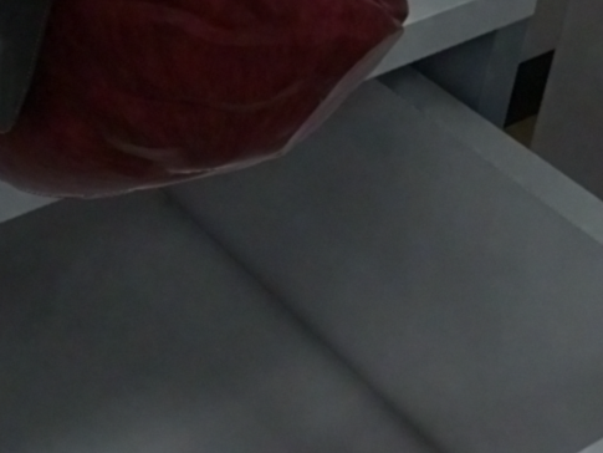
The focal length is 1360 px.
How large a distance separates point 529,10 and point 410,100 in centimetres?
4.6

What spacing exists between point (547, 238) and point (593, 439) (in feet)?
0.216

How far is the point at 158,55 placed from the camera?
193 mm

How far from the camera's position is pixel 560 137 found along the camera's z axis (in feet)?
2.133

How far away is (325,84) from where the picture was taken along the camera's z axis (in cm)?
20.5

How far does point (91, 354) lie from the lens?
51.6 cm

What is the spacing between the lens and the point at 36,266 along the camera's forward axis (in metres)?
0.551

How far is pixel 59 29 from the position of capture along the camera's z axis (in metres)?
0.194

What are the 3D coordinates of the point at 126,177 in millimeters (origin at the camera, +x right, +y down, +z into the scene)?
(-28, -8, 216)

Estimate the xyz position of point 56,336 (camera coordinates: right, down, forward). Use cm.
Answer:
(-9.5, 4.3, 52.1)

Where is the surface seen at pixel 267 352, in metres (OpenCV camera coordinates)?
(-0.013, 0.049, 0.527)

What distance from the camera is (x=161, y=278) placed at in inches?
21.82

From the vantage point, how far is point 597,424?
0.425 m

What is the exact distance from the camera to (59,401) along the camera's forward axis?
49.5 cm

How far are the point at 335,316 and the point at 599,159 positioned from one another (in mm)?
179
